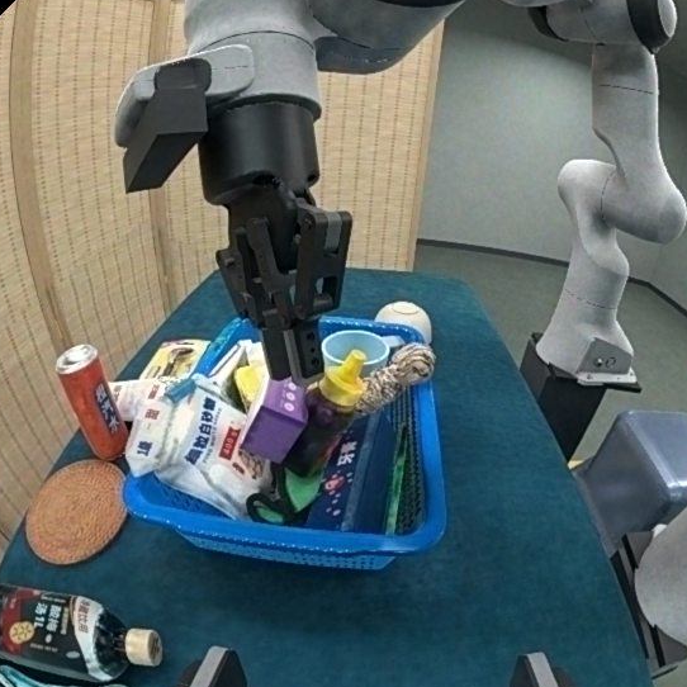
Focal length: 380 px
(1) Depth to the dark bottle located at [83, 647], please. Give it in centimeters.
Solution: 17.2 cm
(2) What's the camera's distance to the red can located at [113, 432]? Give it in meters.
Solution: 0.407 m
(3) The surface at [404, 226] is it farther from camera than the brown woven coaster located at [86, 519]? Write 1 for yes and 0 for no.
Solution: 1
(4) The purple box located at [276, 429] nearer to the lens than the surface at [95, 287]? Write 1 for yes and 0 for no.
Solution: 1
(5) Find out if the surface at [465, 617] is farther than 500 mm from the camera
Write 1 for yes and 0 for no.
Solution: 0
